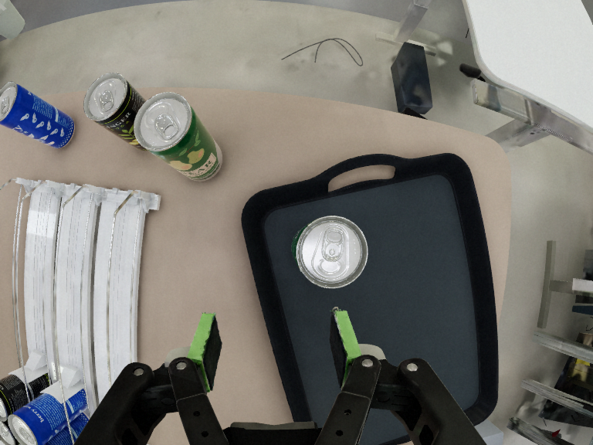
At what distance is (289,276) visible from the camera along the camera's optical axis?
0.333 meters

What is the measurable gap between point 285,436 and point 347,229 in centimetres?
15.0

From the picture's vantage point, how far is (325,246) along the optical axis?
0.208 metres

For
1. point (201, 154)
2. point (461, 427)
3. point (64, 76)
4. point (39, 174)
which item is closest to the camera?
point (461, 427)

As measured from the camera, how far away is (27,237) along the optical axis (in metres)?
0.313

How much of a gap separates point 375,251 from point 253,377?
0.700ft

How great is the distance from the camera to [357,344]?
0.125 meters

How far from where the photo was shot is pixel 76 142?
33.4 centimetres

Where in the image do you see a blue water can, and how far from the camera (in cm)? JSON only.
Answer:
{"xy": [29, 119], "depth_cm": 23.9}

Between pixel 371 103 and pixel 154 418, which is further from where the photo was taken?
pixel 371 103

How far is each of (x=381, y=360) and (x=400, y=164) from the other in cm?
25.5

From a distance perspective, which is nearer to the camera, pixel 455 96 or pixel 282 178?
pixel 282 178

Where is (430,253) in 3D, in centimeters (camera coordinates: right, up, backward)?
(16.7, -3.8, -34.2)

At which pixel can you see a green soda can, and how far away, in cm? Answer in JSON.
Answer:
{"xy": [174, 145], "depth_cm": 21.0}

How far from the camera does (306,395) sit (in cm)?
32.6

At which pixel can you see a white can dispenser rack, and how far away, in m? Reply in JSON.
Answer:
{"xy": [72, 326], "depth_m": 0.310}

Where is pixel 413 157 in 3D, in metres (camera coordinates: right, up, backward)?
(0.149, 0.083, -0.351)

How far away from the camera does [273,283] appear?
0.332 m

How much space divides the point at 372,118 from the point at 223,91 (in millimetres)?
193

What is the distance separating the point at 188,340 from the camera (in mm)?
327
